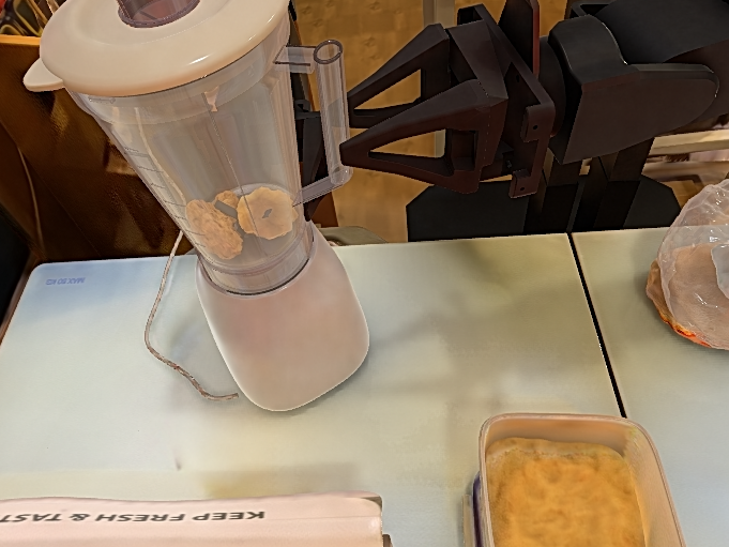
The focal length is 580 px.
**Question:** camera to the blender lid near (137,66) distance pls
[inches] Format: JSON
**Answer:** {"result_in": 9.8}

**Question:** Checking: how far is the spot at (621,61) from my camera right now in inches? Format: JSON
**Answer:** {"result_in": 11.8}

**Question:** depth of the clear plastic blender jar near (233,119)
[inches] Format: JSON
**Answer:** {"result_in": 11.5}

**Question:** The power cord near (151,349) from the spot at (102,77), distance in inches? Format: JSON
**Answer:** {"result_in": 16.0}

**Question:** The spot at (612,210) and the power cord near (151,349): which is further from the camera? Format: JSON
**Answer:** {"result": "spot at (612,210)"}

